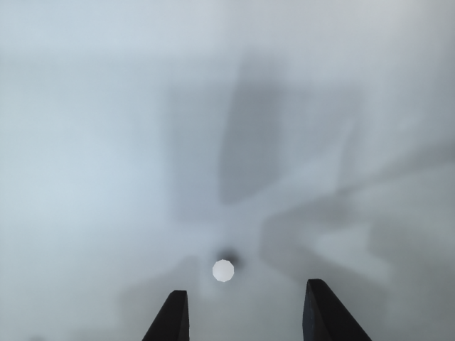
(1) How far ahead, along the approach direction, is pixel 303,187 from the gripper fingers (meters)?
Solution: Around 0.025 meters.
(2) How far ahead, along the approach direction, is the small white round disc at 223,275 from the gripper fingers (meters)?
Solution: Around 0.018 meters.
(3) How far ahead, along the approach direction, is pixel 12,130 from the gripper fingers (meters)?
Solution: Around 0.026 meters.
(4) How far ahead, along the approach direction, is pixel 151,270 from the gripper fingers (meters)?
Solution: Around 0.024 meters.
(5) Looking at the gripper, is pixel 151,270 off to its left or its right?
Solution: Left.
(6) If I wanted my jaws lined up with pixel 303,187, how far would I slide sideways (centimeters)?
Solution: 1.4 centimeters to the right.
